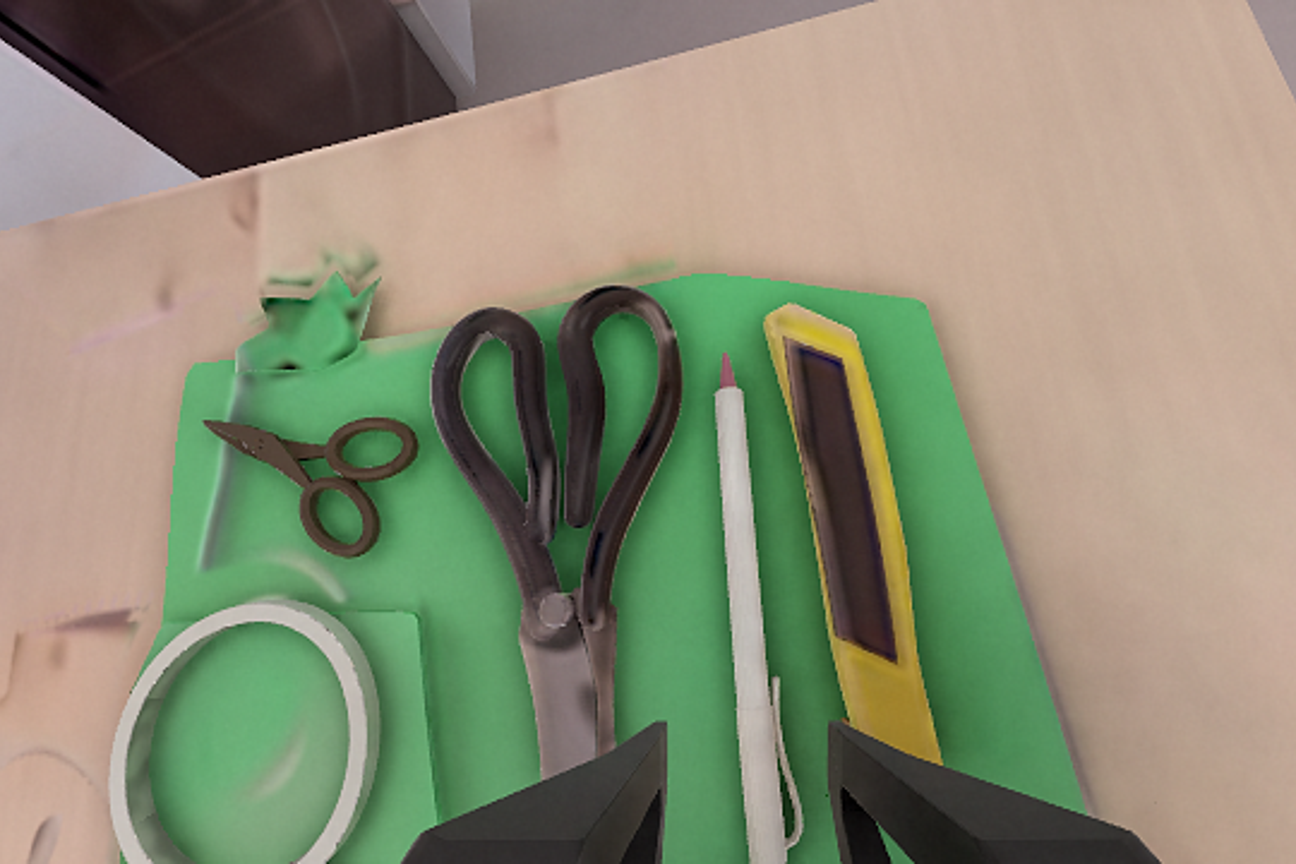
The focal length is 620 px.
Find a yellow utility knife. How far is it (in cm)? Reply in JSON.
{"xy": [853, 606], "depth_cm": 17.5}
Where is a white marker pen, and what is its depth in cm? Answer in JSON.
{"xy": [726, 399], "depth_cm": 20.0}
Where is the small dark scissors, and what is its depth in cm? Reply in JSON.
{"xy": [248, 440], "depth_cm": 22.0}
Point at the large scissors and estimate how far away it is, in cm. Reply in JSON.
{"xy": [572, 718], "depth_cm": 18.4}
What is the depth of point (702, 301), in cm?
21.9
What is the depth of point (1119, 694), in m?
0.182
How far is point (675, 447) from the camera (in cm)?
20.8
